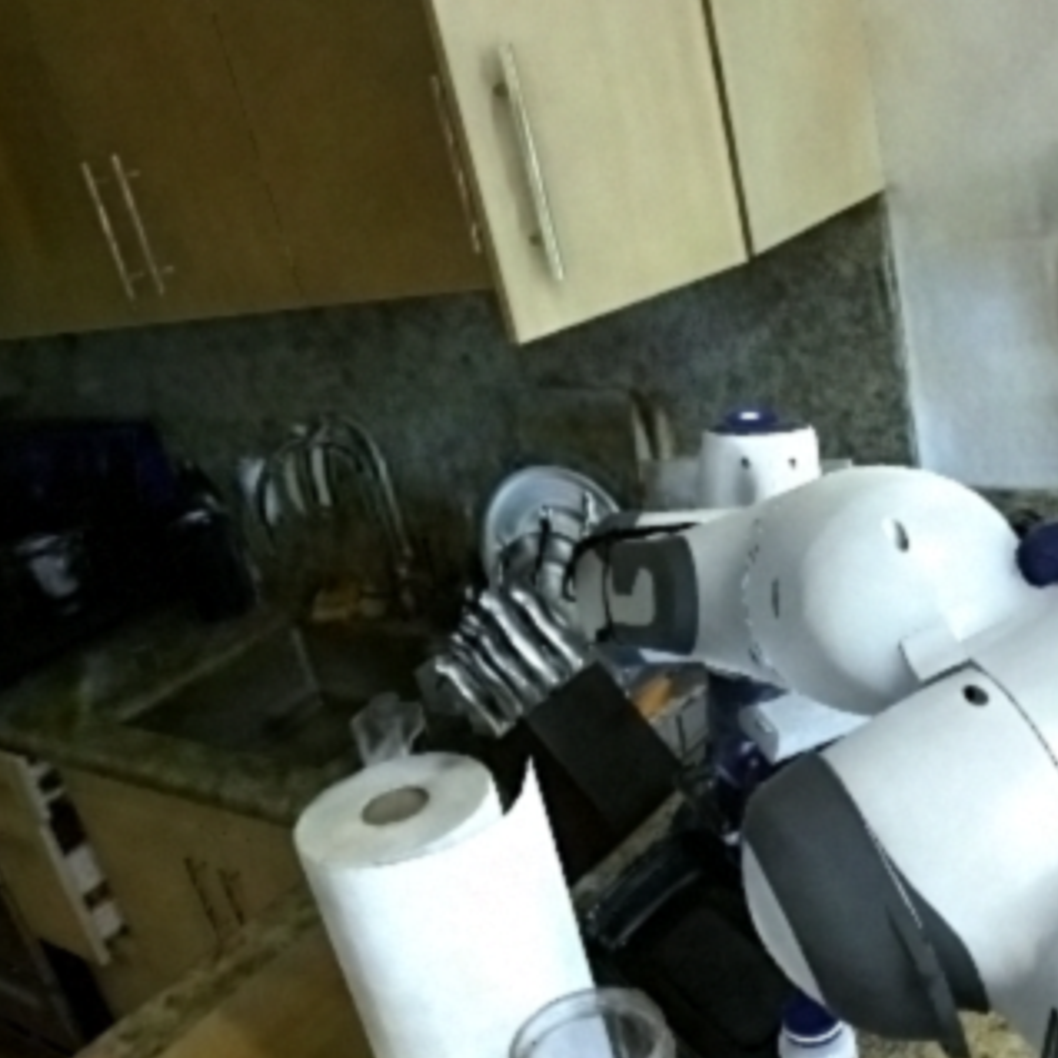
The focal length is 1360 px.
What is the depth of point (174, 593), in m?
2.751
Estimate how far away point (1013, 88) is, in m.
1.431
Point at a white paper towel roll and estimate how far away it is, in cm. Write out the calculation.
Pixel: (444, 976)
Endpoints: (354, 1001), (578, 937)
Apparent span = √((578 - 354)² + (1001 - 937)²) = 233 px
True span ≈ 16.0 cm
Depth = focal length · true span / apparent span = 1360 · 16.0 / 233 = 93.4 cm
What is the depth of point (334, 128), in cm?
160.3
